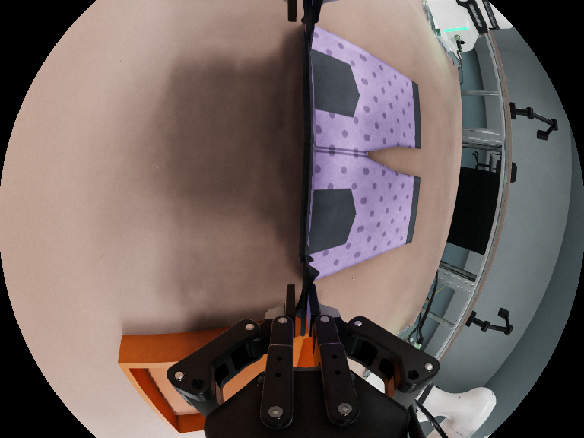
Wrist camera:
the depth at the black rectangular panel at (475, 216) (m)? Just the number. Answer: 1.19
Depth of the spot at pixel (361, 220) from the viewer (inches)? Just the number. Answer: 10
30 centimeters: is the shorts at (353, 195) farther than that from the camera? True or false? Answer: False
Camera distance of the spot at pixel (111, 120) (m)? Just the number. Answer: 0.10
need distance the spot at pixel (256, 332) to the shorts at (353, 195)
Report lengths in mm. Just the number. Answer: 181
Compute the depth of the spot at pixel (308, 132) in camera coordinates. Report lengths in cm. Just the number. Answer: 11
